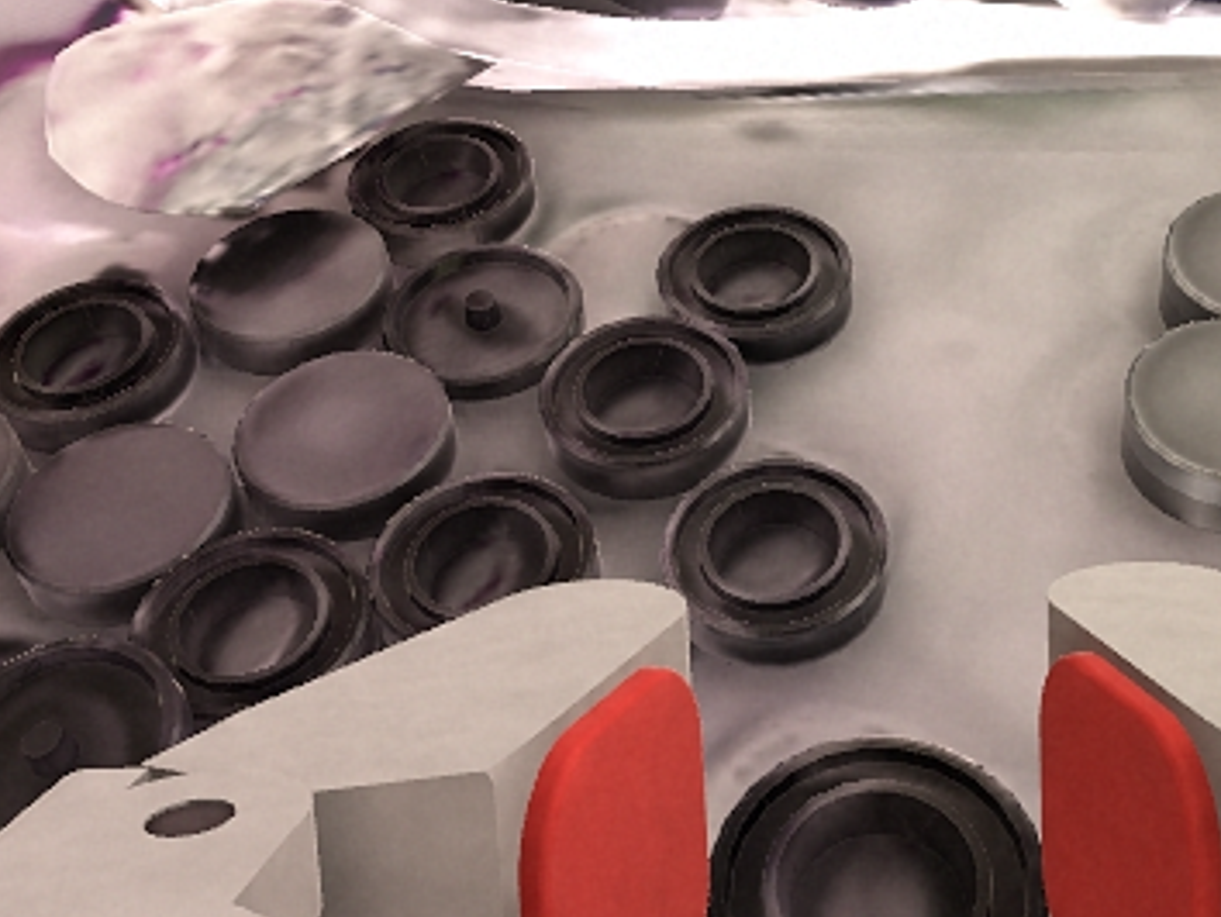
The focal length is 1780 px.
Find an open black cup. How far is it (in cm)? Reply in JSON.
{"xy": [753, 260], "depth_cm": 31.7}
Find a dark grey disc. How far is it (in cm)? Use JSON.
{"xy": [1208, 429], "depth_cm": 27.0}
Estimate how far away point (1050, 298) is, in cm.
31.0
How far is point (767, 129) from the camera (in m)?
0.346
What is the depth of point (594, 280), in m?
0.317
